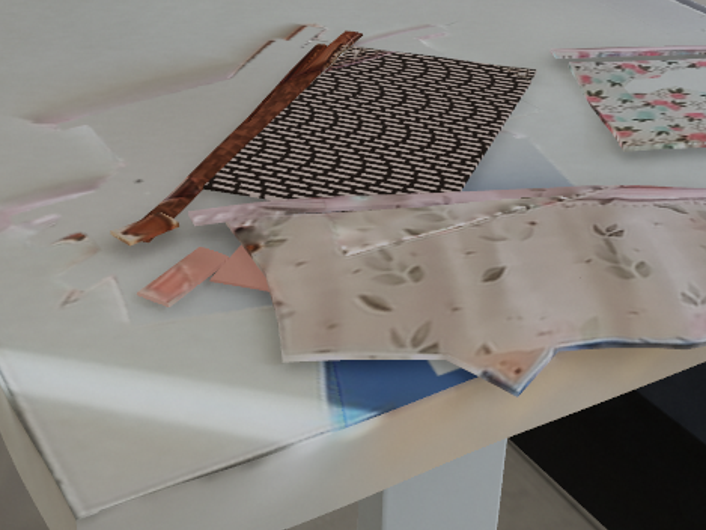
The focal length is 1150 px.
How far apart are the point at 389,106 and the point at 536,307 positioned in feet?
0.640

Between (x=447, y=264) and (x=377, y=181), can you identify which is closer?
(x=447, y=264)

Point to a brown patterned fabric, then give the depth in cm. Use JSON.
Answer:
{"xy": [426, 124], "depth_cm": 58.3}

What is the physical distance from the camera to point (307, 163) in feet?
1.784

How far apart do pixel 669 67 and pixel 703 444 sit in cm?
60.5

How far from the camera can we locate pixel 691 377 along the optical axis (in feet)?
4.096

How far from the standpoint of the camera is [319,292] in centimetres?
44.6

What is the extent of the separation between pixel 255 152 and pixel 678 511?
0.838m

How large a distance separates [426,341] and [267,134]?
18.5 centimetres

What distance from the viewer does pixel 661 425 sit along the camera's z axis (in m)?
1.205

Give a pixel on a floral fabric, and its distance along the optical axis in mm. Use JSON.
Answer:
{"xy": [672, 119], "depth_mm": 594}

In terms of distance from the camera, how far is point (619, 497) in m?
1.304

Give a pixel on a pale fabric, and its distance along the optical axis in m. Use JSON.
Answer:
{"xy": [489, 282], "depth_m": 0.456}

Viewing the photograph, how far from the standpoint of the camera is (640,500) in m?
1.272

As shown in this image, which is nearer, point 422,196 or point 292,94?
point 422,196

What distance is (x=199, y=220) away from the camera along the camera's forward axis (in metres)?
0.483

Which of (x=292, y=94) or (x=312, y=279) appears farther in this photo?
(x=292, y=94)

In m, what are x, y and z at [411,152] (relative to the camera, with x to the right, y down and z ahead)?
(0.028, -0.054, 0.555)

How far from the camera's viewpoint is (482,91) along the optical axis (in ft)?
2.039

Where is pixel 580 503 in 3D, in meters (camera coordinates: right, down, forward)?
(0.272, 0.286, 1.375)
